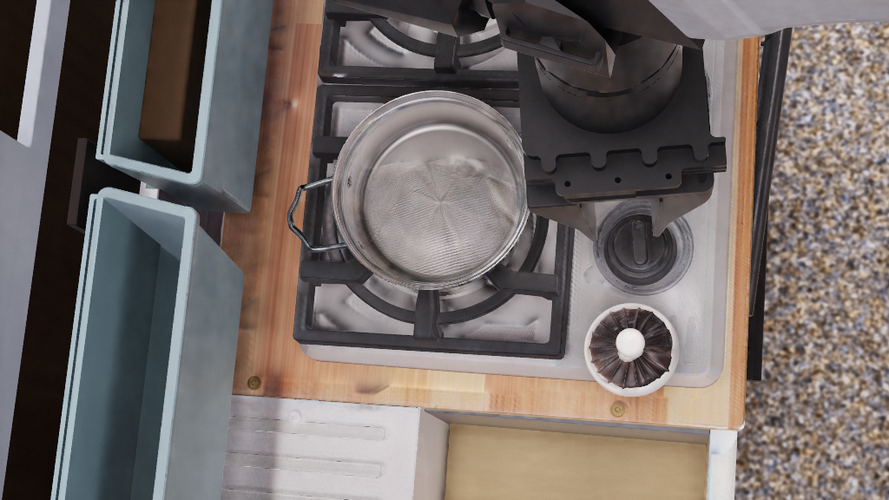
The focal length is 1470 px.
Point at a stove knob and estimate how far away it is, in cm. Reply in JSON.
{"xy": [625, 243], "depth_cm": 72.2}
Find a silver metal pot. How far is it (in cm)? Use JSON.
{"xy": [437, 196], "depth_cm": 73.5}
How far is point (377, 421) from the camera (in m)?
0.750
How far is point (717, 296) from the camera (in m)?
0.727
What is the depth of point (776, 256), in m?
1.265
